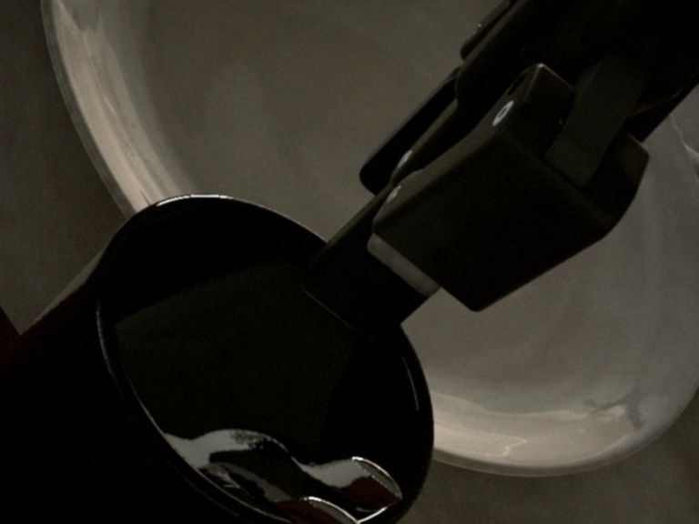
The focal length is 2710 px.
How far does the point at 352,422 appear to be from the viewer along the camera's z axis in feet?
1.929

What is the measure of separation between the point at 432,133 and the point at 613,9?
2.32 inches

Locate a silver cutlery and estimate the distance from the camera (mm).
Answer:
(345, 483), 464 mm

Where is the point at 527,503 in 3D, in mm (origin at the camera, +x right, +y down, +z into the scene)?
(47, 64, 718)

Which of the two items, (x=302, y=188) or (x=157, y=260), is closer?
(x=157, y=260)

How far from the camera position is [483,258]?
0.499m

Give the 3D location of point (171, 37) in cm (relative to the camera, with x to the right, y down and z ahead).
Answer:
(-4.6, -5.9, 70.8)

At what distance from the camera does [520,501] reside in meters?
0.717

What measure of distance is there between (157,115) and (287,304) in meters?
0.112

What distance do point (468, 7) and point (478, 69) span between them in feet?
0.919

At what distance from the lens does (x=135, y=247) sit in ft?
1.832

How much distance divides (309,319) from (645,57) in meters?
0.133

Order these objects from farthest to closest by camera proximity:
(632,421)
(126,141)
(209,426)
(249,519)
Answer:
(632,421)
(126,141)
(209,426)
(249,519)

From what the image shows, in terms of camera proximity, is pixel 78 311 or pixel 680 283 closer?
pixel 78 311

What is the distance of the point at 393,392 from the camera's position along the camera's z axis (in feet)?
1.898

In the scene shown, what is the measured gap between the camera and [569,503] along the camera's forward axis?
2.385 feet

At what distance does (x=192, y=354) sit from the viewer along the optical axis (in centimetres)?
60.7

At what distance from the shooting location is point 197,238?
1.887 feet
